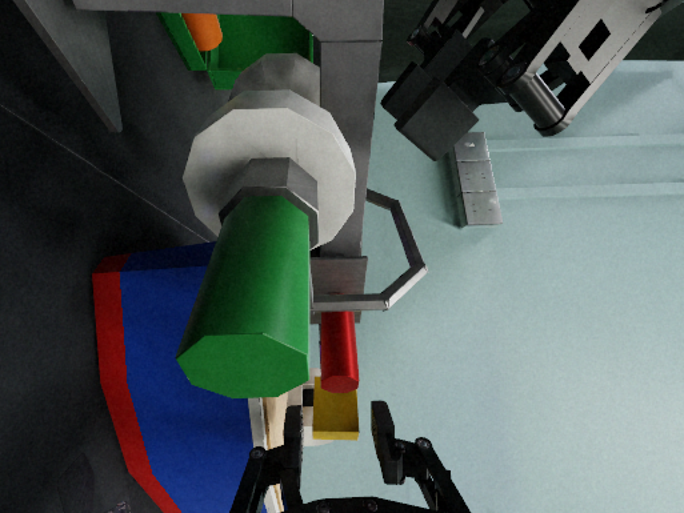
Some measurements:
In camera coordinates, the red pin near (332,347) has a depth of 5.3 in.
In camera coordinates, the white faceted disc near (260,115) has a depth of 2.9 in.
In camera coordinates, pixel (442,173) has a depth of 32.9 in.
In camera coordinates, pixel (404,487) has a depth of 25.6 in.
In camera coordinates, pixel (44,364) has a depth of 4.7 in.
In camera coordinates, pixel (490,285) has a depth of 30.2 in.
